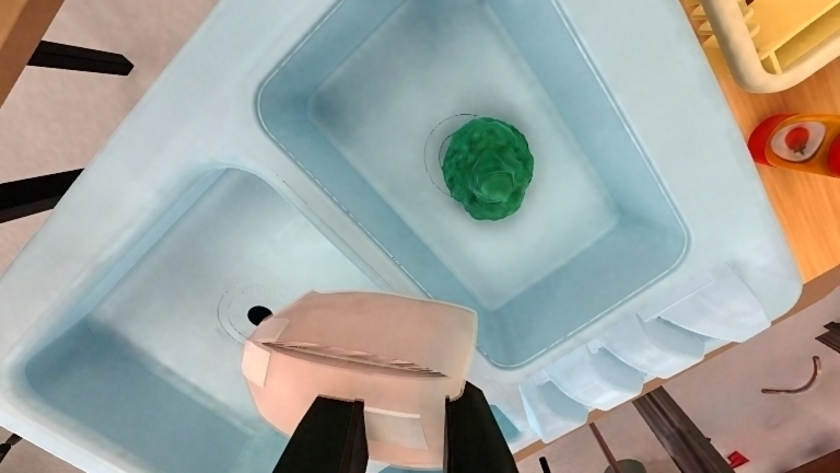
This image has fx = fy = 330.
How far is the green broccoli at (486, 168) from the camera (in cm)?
16.7
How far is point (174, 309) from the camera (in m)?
0.226
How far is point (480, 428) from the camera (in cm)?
8.2
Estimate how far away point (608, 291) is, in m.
0.176
